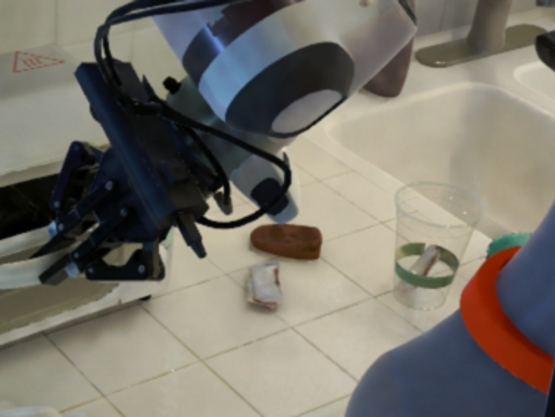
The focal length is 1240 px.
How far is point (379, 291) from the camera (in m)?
1.32
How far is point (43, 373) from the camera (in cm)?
117.5
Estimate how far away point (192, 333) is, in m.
1.24
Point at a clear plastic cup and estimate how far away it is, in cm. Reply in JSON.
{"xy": [437, 208], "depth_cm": 128.9}
